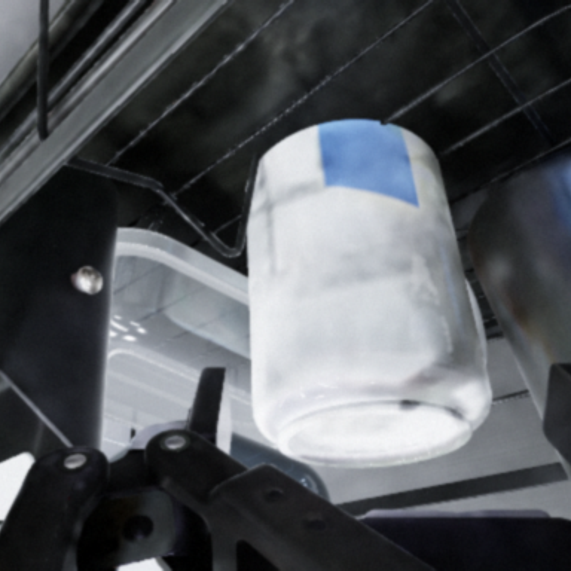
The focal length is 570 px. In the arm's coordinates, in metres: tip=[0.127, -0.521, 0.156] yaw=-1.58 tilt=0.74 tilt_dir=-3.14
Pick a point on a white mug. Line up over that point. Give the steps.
White mug: pixel (338, 198)
Going straight down, the gripper lands at: (340, 113)
Offset right in the image: about -0.008 m
Offset up in the image: about 0.022 m (as if seen from straight overhead; perspective puts the point's pixel below the landing spot)
Image right, in the arm's axes = (cos(yaw), sin(yaw)) = (cos(-1.58), sin(-1.58)) = (-0.009, -1.000)
Image up, in the arm's axes = (-sin(yaw), cos(yaw)) = (1.000, -0.009)
Move = offset right * image right + offset up * image up = -0.008 * (-0.009, -1.000) + 0.022 * (1.000, -0.009) = (0.022, 0.008) m
Goal = tip + move = (0.127, -0.521) + (0.022, 0.008) = (0.149, -0.513) m
Distance to move = sqrt(0.022^2 + 0.008^2) = 0.023 m
Lined up already (within 0.02 m)? 0.023 >= 0.02, so no
